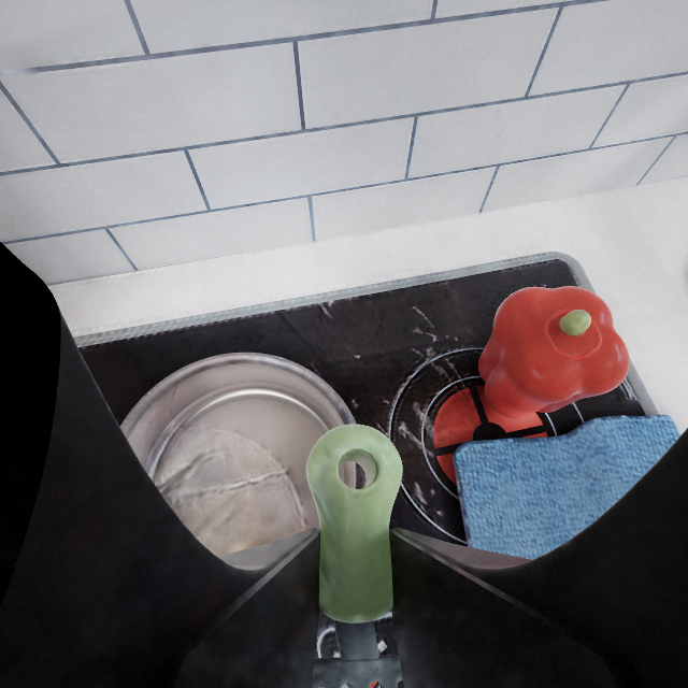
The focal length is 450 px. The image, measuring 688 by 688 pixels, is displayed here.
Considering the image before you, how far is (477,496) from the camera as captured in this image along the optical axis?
18.4 cm

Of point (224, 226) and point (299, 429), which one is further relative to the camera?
point (224, 226)

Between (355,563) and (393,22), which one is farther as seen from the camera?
(393,22)

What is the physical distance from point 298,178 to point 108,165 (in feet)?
0.262

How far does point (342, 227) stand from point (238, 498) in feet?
0.490

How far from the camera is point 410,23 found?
157mm

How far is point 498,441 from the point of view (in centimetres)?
19.3

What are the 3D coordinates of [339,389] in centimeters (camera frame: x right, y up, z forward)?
(-0.2, -2.2, 21.1)

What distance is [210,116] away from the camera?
173 mm

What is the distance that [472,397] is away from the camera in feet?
0.689

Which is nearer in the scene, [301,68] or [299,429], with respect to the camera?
[301,68]

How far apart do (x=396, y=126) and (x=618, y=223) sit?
153 millimetres

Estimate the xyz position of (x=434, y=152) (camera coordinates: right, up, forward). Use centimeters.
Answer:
(4.3, 9.1, 21.3)

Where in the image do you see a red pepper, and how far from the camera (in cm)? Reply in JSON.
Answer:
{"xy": [557, 366], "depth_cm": 15.6}

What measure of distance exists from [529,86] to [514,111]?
0.012 meters

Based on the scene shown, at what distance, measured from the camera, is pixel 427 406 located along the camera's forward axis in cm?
20.8

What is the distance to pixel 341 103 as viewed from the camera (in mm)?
180

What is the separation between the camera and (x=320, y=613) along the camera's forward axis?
173 millimetres
